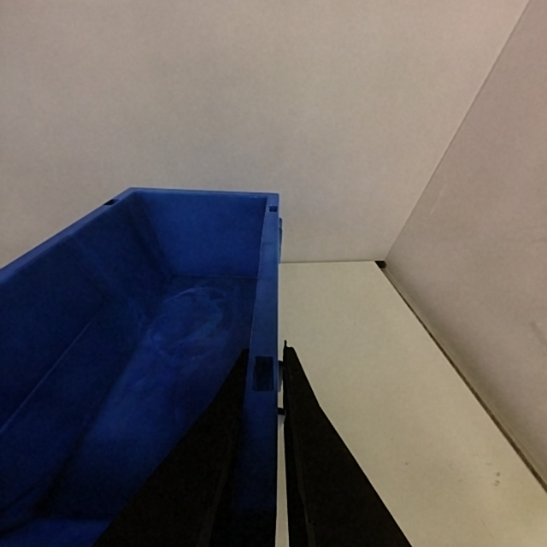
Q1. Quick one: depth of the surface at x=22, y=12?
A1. 223 mm

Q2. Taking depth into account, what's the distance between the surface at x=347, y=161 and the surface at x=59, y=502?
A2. 508 mm

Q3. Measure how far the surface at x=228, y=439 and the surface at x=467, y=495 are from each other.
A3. 358 mm

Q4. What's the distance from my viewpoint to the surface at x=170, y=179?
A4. 355 mm

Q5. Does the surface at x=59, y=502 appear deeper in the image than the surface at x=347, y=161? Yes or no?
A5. No

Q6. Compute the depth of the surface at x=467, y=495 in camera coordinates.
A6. 218 mm

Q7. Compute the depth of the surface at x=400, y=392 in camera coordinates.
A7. 293 mm

